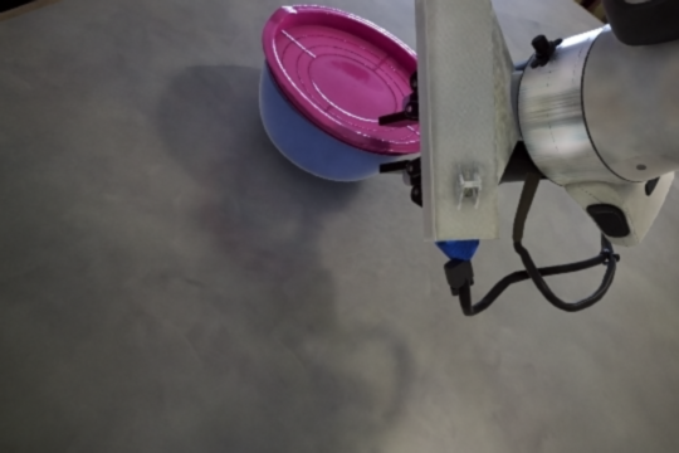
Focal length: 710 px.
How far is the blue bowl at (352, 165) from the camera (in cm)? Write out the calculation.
Real size ≈ 11.4 cm
Edges: (259, 95), (370, 176)
Size in pixels = √((370 - 259)² + (176 - 95)²) = 137 px
Depth = focal length · real size / size in pixels = 710 · 11.4 / 137 = 59.1 cm
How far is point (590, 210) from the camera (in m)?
0.430
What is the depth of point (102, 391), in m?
0.418
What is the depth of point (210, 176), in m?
0.570
